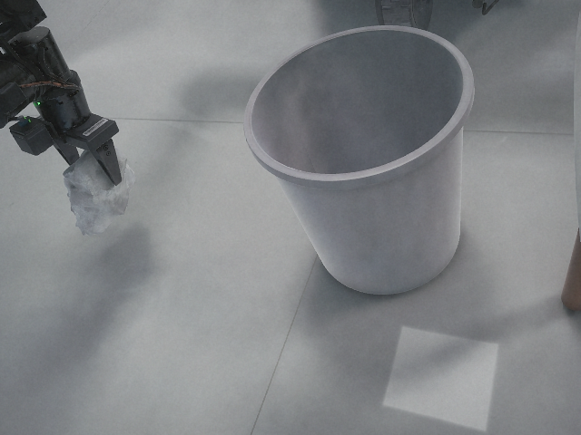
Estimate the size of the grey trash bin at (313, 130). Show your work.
Physical size ≈ 29.5 cm
Edges: (340, 282), (367, 26)
Size in pixels = √((367 − 340)² + (282 − 26)²) = 257 px
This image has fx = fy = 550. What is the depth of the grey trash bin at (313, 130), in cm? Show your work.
Distance from the camera = focal length × physical size / size in pixels = 550 × 29.5 / 257 = 63.1 cm
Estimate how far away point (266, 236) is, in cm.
78.0
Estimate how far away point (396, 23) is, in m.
0.892
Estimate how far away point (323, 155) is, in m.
0.716
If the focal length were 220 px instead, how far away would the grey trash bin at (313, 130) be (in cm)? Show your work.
Distance from the camera = focal length × physical size / size in pixels = 220 × 29.5 / 257 = 25.3 cm
